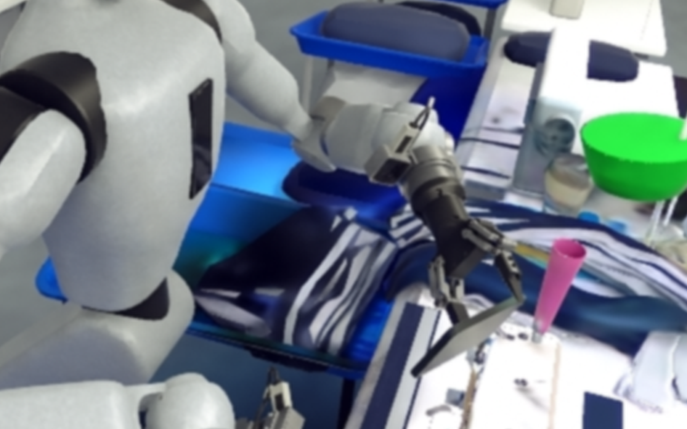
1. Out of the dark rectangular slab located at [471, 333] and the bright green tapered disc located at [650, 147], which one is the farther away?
The bright green tapered disc.
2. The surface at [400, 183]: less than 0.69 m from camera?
No.
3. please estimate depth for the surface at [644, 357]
1.370 m.
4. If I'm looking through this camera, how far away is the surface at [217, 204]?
1.991 m.
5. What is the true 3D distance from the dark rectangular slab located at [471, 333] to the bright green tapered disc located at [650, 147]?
0.841 m.
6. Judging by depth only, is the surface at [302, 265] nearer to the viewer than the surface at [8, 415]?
No.
